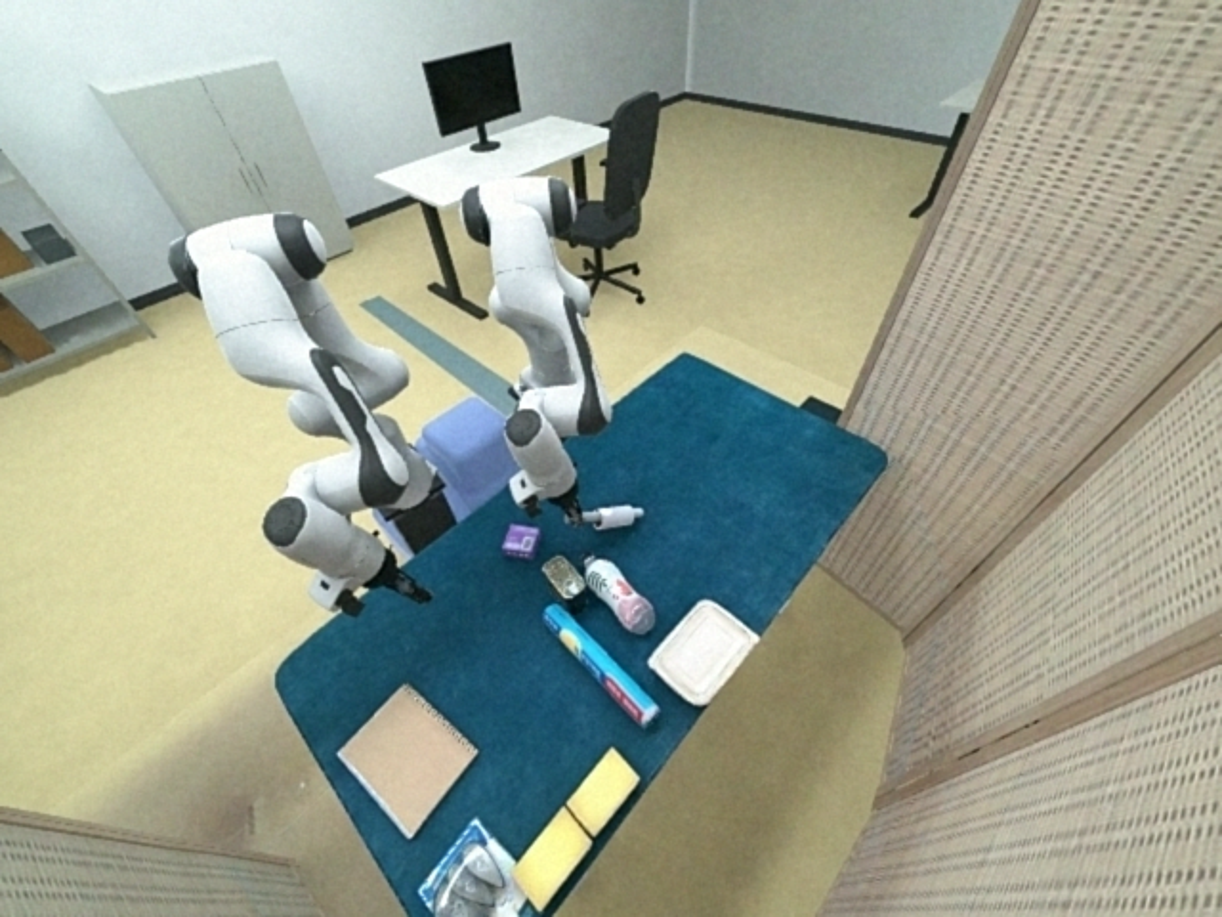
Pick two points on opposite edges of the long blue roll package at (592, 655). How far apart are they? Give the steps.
Real size ≈ 29.7 cm
Endpoints: (548, 607), (652, 721)
Size in the image = √((652 − 548)² + (721 − 607)²) = 154 px
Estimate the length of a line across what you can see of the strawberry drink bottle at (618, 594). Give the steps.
Real size ≈ 19.8 cm
Endpoints: (586, 560), (650, 628)
Size in the image = √((650 − 586)² + (628 − 560)²) = 93 px
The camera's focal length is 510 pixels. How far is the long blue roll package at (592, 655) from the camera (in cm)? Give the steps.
Distance = focal length × real size ÷ size in the image = 510 × 29.7 ÷ 154 = 98.4 cm
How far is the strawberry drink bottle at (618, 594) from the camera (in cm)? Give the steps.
Distance = focal length × real size ÷ size in the image = 510 × 19.8 ÷ 93 = 108.6 cm
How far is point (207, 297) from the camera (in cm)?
71.3
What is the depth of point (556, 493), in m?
0.982
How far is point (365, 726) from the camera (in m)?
0.955
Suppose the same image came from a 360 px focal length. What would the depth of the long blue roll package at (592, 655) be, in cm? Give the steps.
Distance = focal length × real size ÷ size in the image = 360 × 29.7 ÷ 154 = 69.4 cm
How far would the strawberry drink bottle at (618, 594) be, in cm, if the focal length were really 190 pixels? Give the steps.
Distance = focal length × real size ÷ size in the image = 190 × 19.8 ÷ 93 = 40.5 cm
